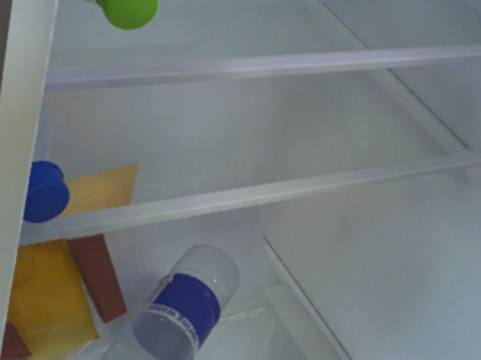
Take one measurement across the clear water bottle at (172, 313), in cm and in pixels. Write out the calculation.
Actual size ≈ 7.1 cm
Edge pixels: (148, 295), (207, 338)
Size in pixels = √((207 − 148)² + (338 − 295)²) = 73 px
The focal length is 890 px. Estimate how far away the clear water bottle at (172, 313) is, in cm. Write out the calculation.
Distance from the camera = focal length × actual size / size in pixels = 890 × 7.1 / 73 = 86.6 cm
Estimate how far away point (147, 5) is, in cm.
47.5
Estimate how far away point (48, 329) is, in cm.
77.4
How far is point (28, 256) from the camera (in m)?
0.822
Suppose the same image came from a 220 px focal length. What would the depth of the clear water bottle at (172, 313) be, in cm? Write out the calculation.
Distance from the camera = focal length × actual size / size in pixels = 220 × 7.1 / 73 = 21.4 cm
